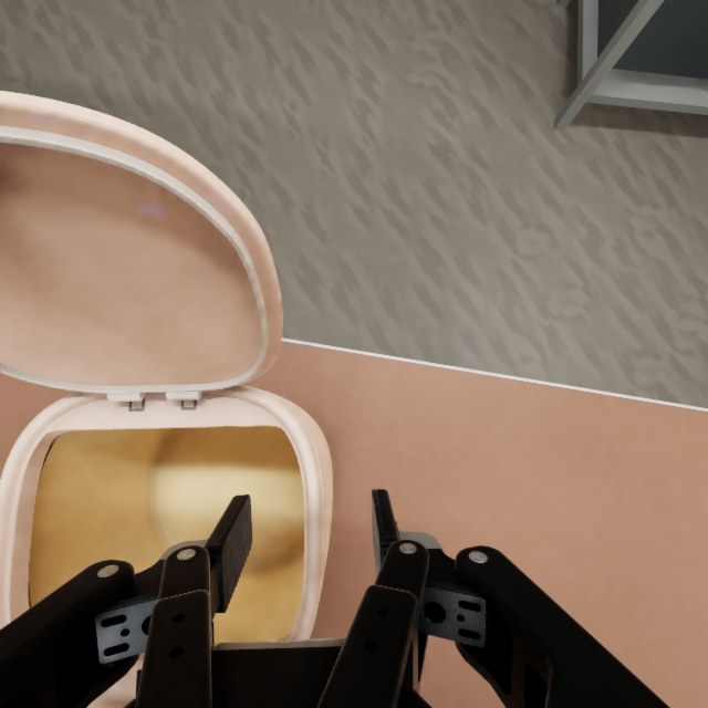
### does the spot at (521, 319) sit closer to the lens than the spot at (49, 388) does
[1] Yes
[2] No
2

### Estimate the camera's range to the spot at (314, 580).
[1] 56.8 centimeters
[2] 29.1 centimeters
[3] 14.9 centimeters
3

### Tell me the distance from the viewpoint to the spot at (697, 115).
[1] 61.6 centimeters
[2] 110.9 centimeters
2

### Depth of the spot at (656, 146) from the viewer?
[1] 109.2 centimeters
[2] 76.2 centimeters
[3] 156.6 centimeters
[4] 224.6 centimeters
1

